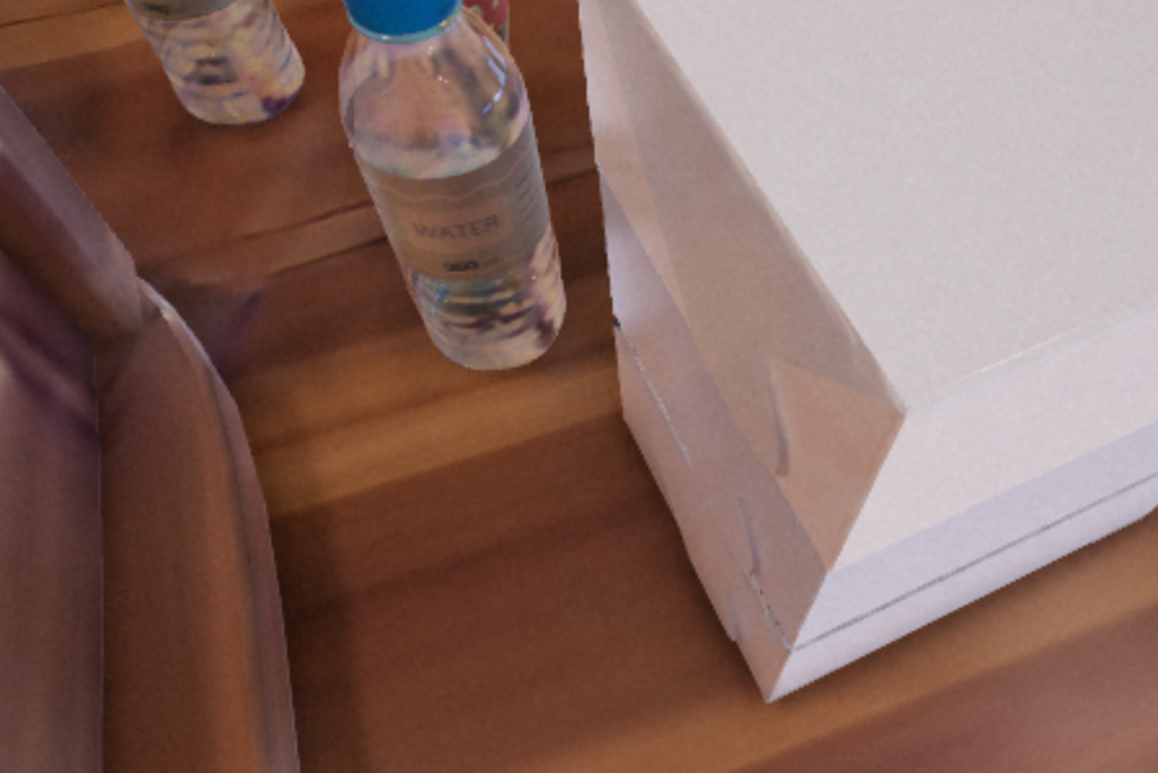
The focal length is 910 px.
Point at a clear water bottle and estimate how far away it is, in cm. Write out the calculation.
Location: (458, 143)
Edges: (375, 201), (539, 168)
Size in the image = sqrt((539 - 375)^2 + (201 - 168)^2) = 167 px
Actual size: about 5.3 cm
Depth = focal length * actual size / size in the image = 910 * 5.3 / 167 = 28.9 cm
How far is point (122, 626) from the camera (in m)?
0.276
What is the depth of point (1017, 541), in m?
0.265
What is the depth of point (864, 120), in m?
0.148
